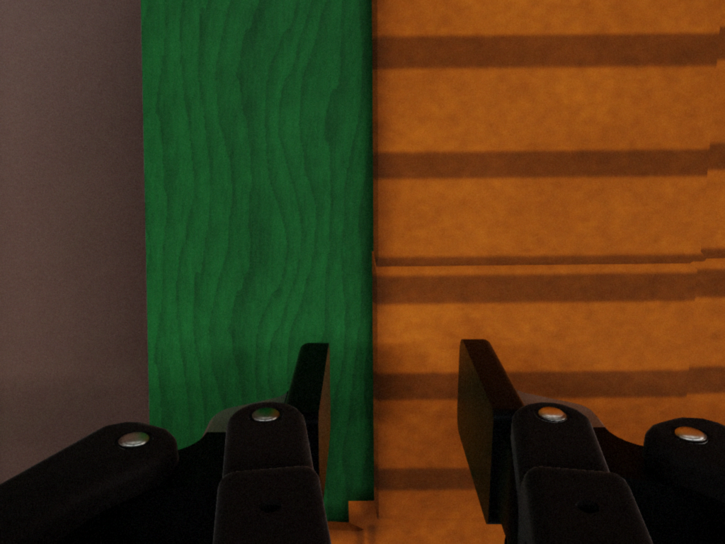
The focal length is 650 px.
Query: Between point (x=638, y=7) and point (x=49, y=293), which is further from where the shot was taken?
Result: That would be point (x=49, y=293).
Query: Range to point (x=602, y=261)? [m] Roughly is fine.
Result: Maybe 0.16m.
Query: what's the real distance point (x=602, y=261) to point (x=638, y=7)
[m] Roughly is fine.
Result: Approximately 0.06m.
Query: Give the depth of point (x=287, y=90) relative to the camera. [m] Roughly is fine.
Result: 0.16m or so.
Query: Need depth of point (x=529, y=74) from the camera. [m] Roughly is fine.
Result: The camera is 0.15m from point (x=529, y=74).
